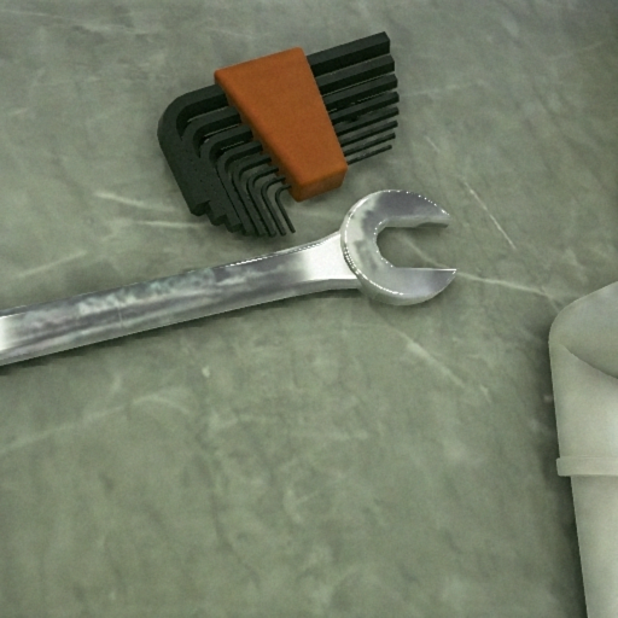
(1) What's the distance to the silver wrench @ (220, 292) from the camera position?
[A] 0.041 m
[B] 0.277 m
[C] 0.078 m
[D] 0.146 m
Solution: [D]
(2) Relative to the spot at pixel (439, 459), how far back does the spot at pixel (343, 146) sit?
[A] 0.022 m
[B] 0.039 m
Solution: [A]
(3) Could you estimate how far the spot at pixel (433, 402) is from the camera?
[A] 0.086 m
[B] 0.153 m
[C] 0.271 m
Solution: [B]
